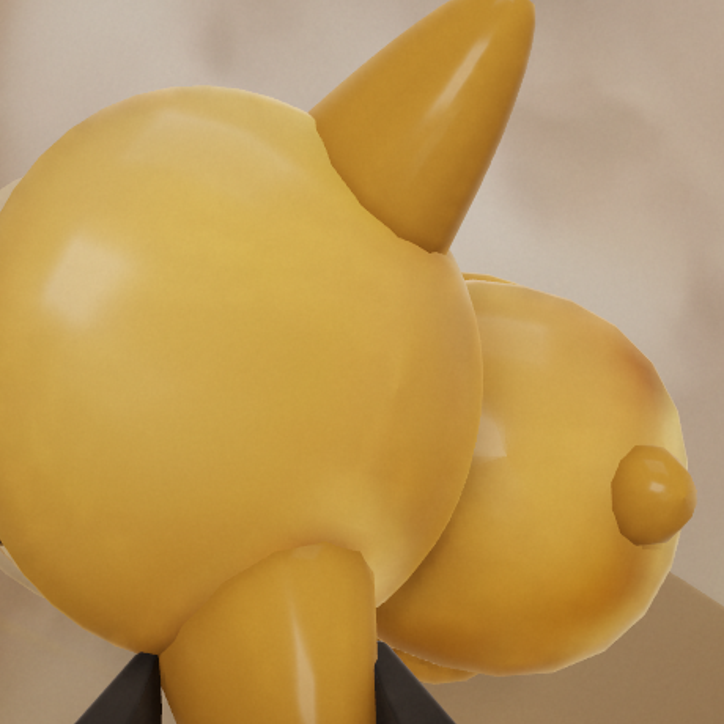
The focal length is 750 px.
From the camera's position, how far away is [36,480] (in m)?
0.087

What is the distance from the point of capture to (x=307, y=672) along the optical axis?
8.9cm

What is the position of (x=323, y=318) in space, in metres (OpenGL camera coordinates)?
(-0.005, 0.006, -0.099)

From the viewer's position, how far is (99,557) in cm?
9.1

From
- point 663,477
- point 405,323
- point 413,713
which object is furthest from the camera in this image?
point 663,477

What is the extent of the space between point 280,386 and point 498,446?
0.054m

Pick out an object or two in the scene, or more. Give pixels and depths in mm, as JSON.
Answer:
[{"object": "yellow toy dog", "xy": [128, 425], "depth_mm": 89}]

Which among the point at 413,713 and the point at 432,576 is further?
the point at 432,576

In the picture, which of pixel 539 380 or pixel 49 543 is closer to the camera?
pixel 49 543

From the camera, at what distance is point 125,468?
0.089 m

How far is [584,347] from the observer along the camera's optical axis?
14.6 cm

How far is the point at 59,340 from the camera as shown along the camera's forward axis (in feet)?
0.287

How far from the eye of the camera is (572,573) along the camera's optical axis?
135mm

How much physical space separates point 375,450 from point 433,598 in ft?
0.160

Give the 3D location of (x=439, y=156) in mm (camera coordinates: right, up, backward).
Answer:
(10, 28, -106)

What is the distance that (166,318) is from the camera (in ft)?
0.299

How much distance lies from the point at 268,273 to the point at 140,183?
0.065 ft

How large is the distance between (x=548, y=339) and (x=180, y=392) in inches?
3.12
